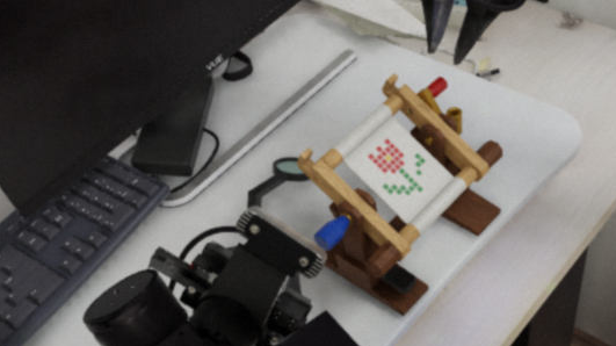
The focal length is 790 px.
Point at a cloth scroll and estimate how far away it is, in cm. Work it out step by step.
Pixel: (381, 156)
Edges: (357, 125), (444, 209)
Size in pixels = sqrt((444 - 357)^2 + (209 - 125)^2) = 121 px
True size ≈ 11.4 cm
Depth = focal length * true size / size in pixels = 790 * 11.4 / 121 = 74.4 cm
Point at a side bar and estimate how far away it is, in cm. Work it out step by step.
Pixel: (332, 188)
Edges: (300, 154), (405, 255)
Size in pixels = sqrt((405 - 300)^2 + (255 - 154)^2) = 146 px
True size ≈ 13.2 cm
Depth = focal length * true size / size in pixels = 790 * 13.2 / 146 = 71.4 cm
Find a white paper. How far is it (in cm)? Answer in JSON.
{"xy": [375, 16], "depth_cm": 103.1}
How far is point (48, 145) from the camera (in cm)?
77.9
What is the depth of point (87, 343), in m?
0.794
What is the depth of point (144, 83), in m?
0.836
